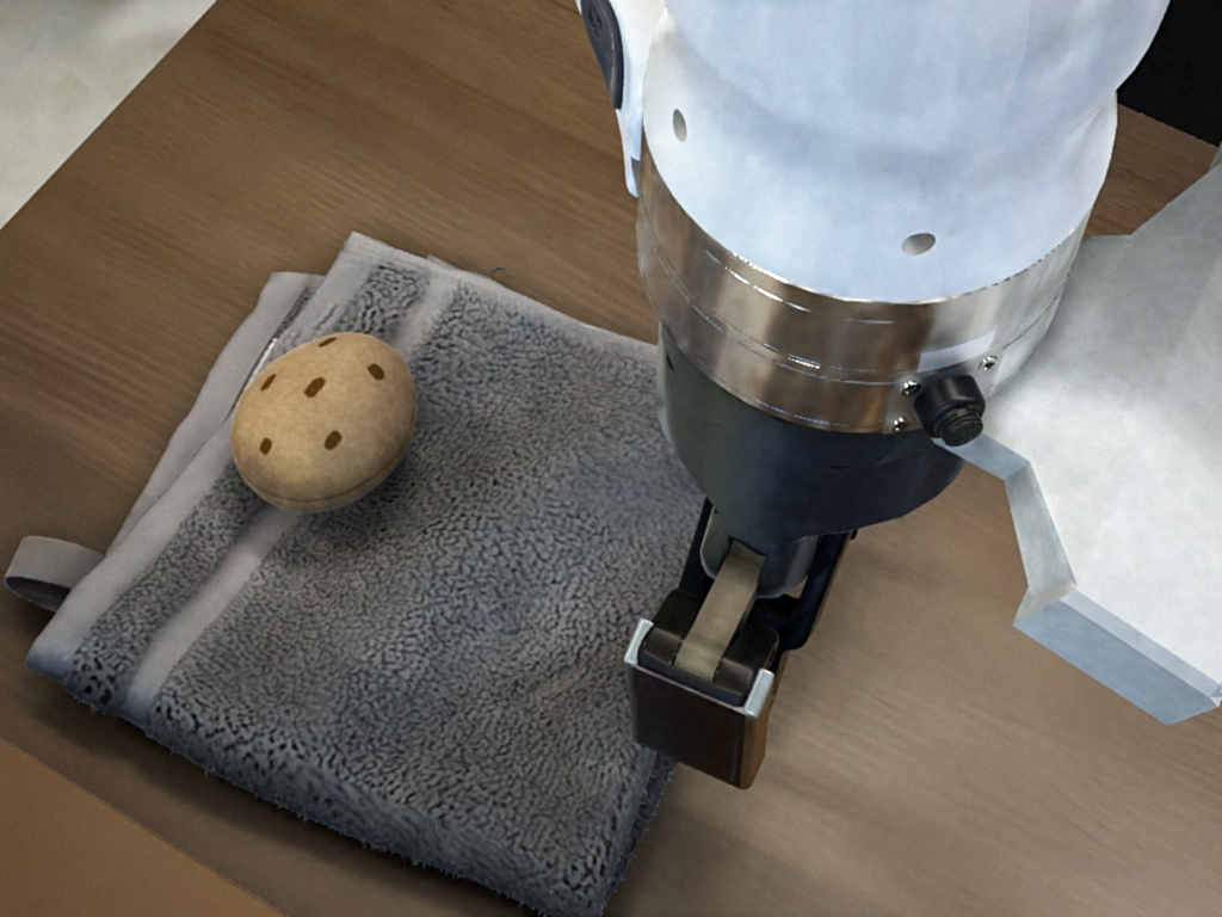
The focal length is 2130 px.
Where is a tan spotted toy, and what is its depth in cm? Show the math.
Pixel: (357, 393)
Edges: (243, 478), (409, 368)
Apparent span = √((409 - 243)² + (478 - 368)²) = 199 px
Physical span ≈ 5.5 cm
Depth = focal length × physical span / apparent span = 2130 × 5.5 / 199 = 58.9 cm
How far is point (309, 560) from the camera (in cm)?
59.6
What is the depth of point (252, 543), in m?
0.599
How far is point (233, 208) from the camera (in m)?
0.682
